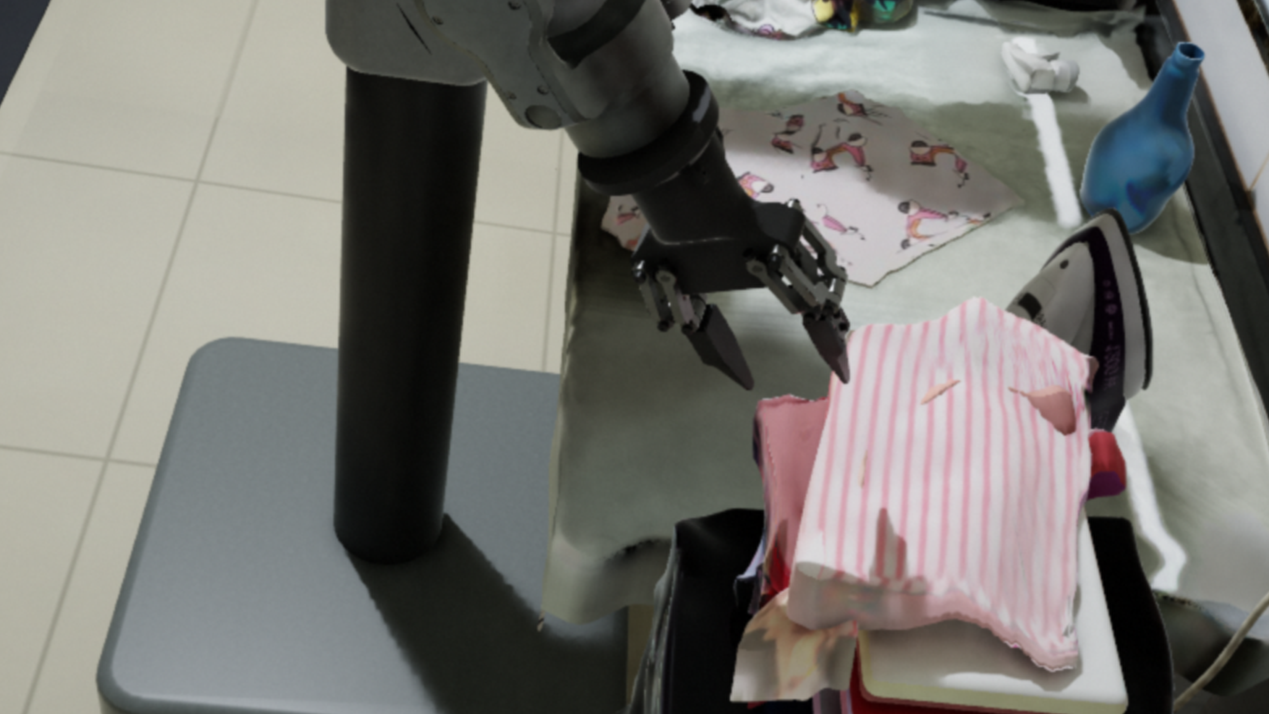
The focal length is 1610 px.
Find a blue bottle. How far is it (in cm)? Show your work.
Pixel: (1127, 165)
Endpoints: (1122, 113), (1191, 165)
Size in pixels = √((1191 - 1122)² + (165 - 113)²) = 86 px
Real size ≈ 8.1 cm
Distance = focal length × real size / size in pixels = 1610 × 8.1 / 86 = 151.6 cm
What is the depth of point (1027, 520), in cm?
89.1
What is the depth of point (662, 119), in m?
0.742
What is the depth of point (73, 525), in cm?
217.5
